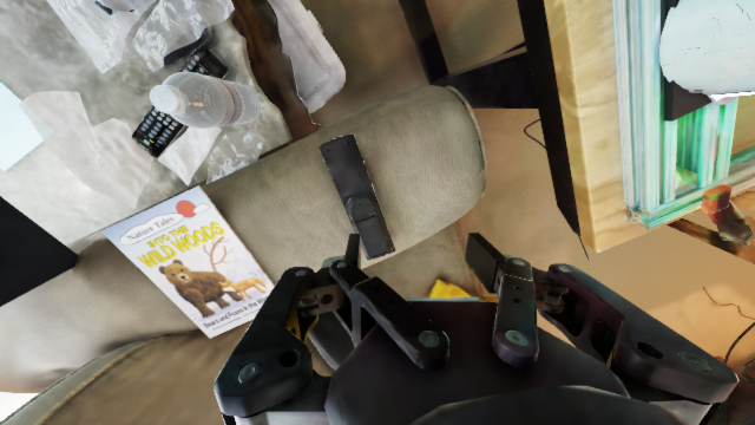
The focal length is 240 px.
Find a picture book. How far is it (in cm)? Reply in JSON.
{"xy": [172, 234], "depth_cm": 34.9}
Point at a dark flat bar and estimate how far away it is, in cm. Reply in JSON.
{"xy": [353, 184], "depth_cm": 33.6}
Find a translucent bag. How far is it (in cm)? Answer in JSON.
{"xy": [169, 18], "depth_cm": 33.3}
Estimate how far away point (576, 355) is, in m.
0.073
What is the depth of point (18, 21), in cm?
35.7
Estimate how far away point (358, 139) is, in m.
0.352
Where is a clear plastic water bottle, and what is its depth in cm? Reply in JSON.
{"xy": [210, 98], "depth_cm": 27.8}
